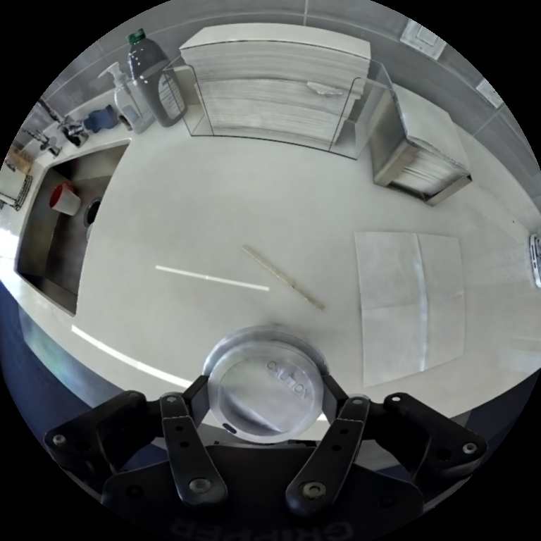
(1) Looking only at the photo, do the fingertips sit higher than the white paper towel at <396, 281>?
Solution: no
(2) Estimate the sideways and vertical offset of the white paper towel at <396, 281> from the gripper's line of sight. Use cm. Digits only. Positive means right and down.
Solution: 18.9, -8.3
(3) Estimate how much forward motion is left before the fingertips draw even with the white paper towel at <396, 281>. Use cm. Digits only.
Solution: 12.2
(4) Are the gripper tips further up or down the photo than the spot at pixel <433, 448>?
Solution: up
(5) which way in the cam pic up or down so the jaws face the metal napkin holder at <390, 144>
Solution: up
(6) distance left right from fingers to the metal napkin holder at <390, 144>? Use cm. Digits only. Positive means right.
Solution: 17.9
